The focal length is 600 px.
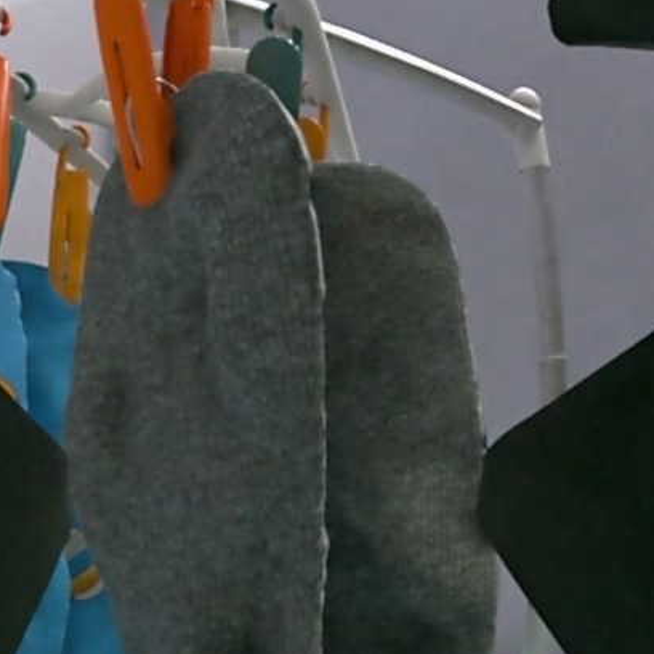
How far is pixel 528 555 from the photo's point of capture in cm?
7.2

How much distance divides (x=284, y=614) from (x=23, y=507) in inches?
2.66

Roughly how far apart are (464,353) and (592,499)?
0.091 metres

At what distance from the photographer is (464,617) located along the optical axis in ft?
0.417

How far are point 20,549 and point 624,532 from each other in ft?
0.216

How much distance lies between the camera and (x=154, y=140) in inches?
5.04

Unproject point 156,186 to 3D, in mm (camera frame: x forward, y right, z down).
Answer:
(132, -39, -33)

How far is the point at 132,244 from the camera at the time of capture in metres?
0.139

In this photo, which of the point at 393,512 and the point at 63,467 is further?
the point at 393,512

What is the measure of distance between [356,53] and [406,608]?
0.300m

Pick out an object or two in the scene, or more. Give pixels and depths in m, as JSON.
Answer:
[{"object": "grey sock", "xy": [226, 632], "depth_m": 0.118}]

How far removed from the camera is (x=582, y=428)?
0.064 metres

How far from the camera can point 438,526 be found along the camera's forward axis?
132mm

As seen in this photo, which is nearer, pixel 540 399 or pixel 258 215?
pixel 258 215

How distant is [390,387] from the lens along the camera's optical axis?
154 mm

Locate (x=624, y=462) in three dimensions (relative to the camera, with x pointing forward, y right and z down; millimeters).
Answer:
(56, 31, 14)

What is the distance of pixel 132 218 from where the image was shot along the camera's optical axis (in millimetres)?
140
